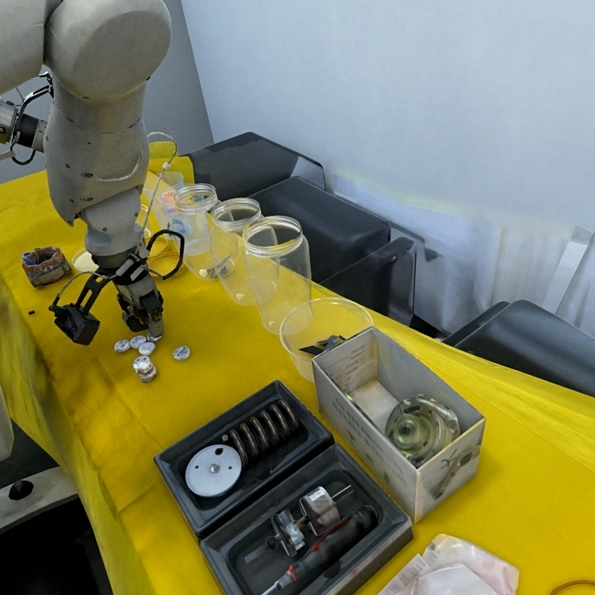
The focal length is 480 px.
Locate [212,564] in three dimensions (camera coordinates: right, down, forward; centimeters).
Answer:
(-8.3, 26.7, 49.7)

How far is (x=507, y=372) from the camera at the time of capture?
756 millimetres

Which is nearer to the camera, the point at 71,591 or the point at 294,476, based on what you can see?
the point at 294,476

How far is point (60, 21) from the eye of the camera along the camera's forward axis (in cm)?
33.3

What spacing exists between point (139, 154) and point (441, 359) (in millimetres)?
516

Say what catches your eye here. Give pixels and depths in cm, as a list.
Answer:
- open cardboard box (390, 371): 64.5 cm
- disc (217, 478): 57.8 cm
- tall clear jar (282, 265): 69.3 cm
- motor rotor (291, 537): 51.2 cm

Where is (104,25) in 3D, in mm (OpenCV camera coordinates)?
(-134, -189, 337)

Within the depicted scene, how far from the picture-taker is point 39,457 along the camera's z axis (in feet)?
5.36

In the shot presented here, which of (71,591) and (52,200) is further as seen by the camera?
(71,591)

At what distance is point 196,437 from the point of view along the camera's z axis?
0.62m

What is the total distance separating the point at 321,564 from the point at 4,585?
833 millimetres

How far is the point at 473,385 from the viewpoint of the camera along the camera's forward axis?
2.259 feet

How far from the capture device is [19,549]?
3.502 feet

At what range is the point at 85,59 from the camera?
13.85 inches

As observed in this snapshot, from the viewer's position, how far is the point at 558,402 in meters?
0.68

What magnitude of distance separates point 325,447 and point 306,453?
26mm

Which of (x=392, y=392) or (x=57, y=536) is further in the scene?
(x=57, y=536)

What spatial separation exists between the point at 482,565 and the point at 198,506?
0.31 metres
